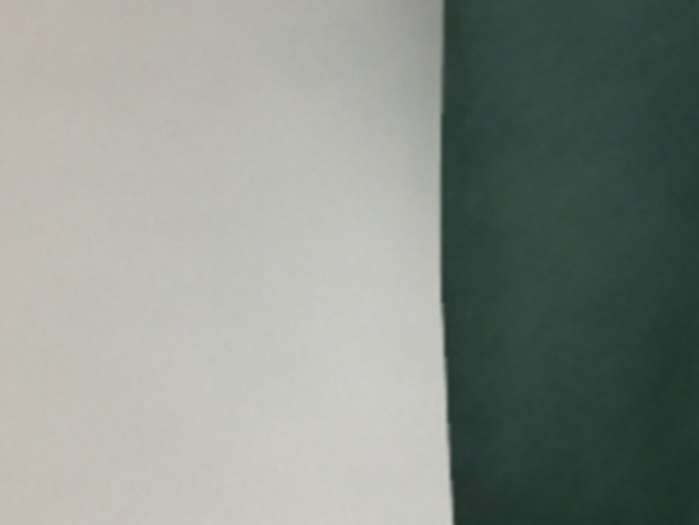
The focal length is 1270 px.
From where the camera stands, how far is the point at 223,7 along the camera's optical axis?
0.137 m

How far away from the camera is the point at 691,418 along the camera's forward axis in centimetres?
10.3

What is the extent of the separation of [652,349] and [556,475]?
1.3 centimetres

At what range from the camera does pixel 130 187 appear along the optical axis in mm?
148

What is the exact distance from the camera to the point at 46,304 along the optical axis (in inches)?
6.13

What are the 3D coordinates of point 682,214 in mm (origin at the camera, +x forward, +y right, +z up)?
(97, 26, 4)

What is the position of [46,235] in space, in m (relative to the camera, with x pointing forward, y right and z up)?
(0.151, -0.034, 0.003)

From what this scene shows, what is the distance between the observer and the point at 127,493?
0.170m

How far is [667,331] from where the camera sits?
0.329 ft

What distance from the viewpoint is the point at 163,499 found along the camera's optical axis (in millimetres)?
170

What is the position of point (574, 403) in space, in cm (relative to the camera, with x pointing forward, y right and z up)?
(10.0, 1.8, -1.1)

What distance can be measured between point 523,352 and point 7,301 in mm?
77

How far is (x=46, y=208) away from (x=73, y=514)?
0.148 ft

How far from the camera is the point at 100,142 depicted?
0.476 ft

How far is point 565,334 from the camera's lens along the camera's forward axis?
99mm
